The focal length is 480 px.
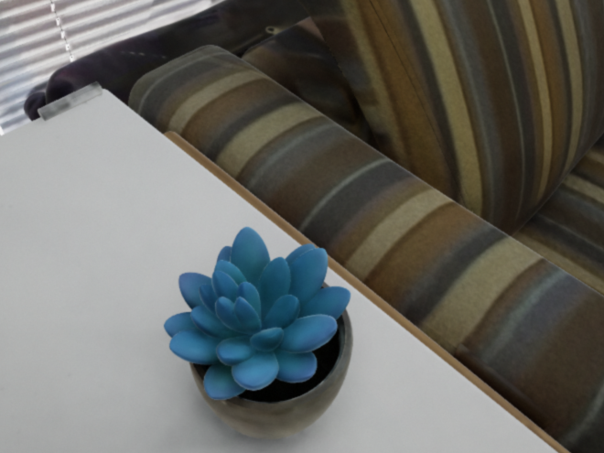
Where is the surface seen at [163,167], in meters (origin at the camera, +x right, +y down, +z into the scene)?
(-0.087, -0.037, 0.300)

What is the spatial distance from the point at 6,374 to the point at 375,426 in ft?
0.543

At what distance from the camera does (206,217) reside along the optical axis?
27.4 centimetres

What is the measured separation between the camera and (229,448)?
7.55 inches

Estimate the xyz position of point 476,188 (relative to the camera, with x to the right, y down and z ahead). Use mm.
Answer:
(167, -36, 478)

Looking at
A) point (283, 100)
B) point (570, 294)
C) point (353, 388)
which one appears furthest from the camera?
point (283, 100)

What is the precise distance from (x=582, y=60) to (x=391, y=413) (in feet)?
1.714

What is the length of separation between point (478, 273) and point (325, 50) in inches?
14.82

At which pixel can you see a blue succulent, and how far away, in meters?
(292, 371), 0.143 meters

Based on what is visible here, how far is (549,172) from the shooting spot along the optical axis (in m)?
0.578

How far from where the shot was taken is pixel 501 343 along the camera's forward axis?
28.7 cm

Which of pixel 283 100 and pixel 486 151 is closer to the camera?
pixel 283 100

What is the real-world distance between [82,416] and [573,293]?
0.955 feet

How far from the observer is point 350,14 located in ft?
1.286

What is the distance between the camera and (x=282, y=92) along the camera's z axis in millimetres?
433

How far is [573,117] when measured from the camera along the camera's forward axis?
57.7cm

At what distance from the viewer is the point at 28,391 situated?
0.668 feet

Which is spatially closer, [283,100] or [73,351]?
[73,351]
